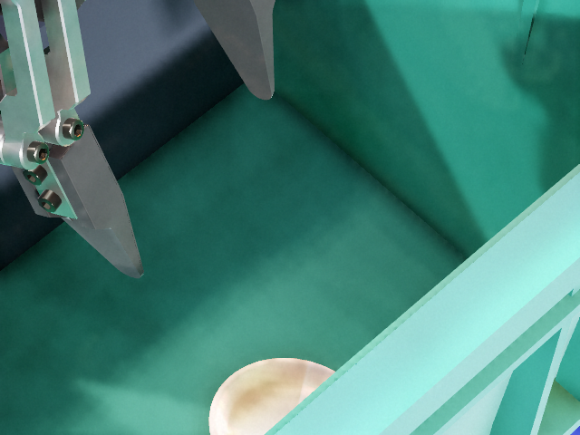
What depth would a depth sensor at the camera report for the spot at pixel (376,282)? Tell me briefly.
The spot at pixel (376,282) sits about 72.4cm away.

closest to cam between the spot at pixel (349,160) and the spot at pixel (567,115)? Tell me briefly.
the spot at pixel (567,115)

Is the spot at pixel (263,13) less than 37cm out from the lens? Return a boolean.
False

